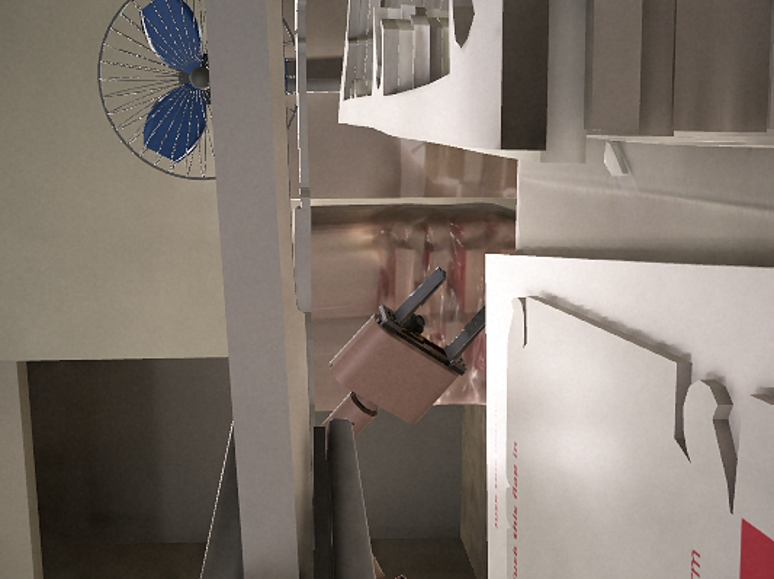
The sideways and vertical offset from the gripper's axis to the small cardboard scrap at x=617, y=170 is 18.5 cm to the right and 9.2 cm down.
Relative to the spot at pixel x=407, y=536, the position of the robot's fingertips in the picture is higher.
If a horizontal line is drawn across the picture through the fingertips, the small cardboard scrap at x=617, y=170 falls above it.
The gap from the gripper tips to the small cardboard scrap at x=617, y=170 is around 41.6 cm.
